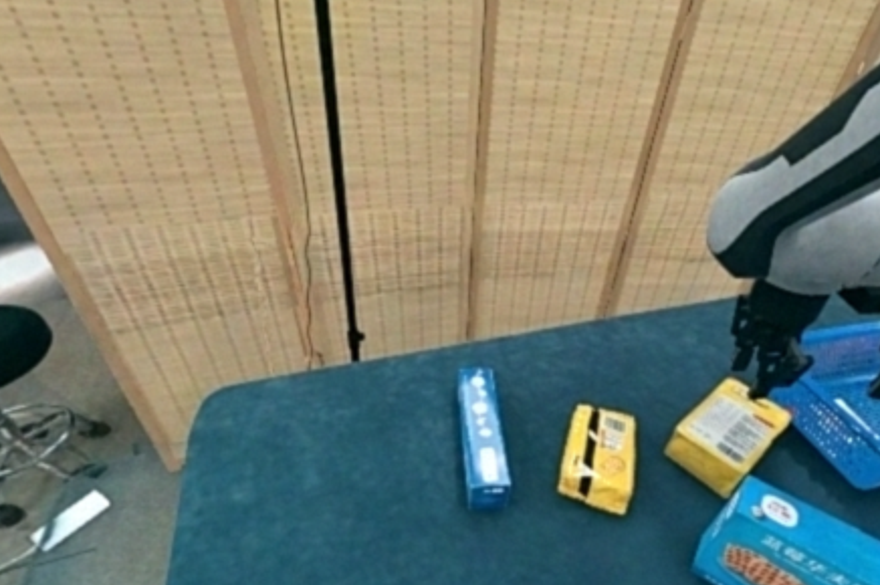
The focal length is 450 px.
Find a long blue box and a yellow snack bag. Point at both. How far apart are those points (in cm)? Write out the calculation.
Long blue box: pixel (479, 462), depth ≈ 58.3 cm
Yellow snack bag: pixel (586, 452), depth ≈ 61.0 cm
Gap in the image plane ≈ 14.3 cm
Depth gap = 61.0 - 58.3 = 2.7 cm
Straight-line distance = sqrt(gap in the image plane^2 + depth gap^2) = sqrt(14.3^2 + 2.7^2) = 14.6 cm
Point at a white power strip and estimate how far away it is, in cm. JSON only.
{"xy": [47, 535], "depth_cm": 127.5}
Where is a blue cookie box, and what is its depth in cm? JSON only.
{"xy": [844, 577], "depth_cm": 42.6}
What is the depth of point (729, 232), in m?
0.373
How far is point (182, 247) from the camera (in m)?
1.099
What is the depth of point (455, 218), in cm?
132.0
